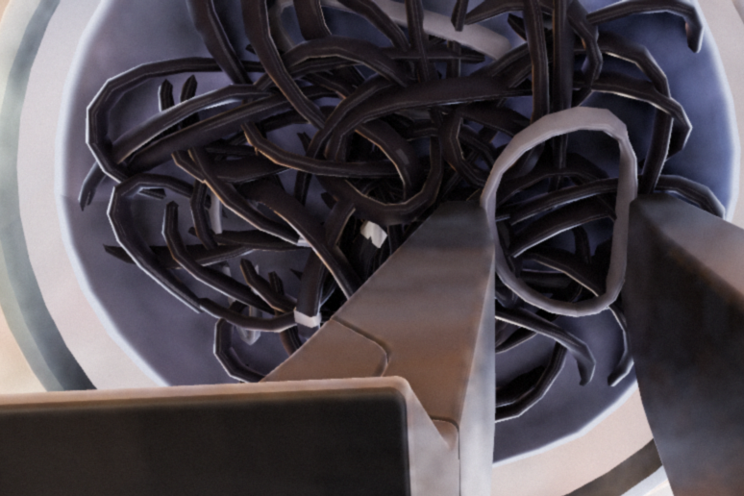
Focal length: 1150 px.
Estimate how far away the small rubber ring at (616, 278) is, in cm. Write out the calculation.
True span ≈ 1.5 cm
Edges: (480, 196), (628, 218)
Span in pixels = √((628 - 480)² + (218 - 196)²) = 150 px
Depth = focal length × true span / span in pixels = 1150 × 1.5 / 150 = 11.5 cm
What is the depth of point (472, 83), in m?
0.11
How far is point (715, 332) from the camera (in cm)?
8.8
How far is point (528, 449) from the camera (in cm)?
13.0
